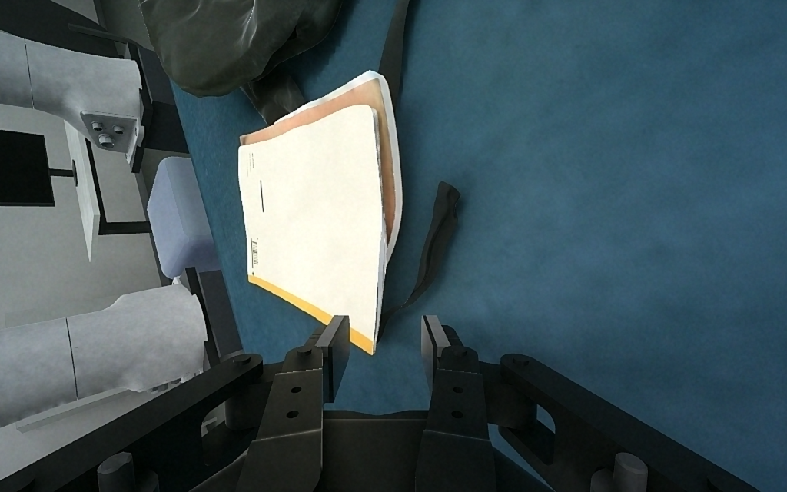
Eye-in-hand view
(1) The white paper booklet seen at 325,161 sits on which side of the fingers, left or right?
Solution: Left, I think.
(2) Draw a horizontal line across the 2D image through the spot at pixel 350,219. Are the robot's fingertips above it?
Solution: No.
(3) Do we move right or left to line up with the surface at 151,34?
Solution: That's left.
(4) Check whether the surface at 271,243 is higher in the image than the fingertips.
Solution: Yes.
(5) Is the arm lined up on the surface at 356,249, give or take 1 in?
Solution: No.
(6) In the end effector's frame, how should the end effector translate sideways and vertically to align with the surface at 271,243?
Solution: Aligning the claw with the surface at 271,243 in the tool frame takes 11.2 cm to the left and 3.1 cm up.
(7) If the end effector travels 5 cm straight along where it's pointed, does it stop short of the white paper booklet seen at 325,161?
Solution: Yes.
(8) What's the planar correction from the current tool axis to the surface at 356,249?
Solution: Move 1.9 cm to the left and 3.7 cm up.
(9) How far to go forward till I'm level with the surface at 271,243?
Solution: I'd say 14.6 cm.
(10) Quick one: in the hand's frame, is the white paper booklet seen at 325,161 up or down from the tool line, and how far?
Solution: Shift 9.4 cm up.
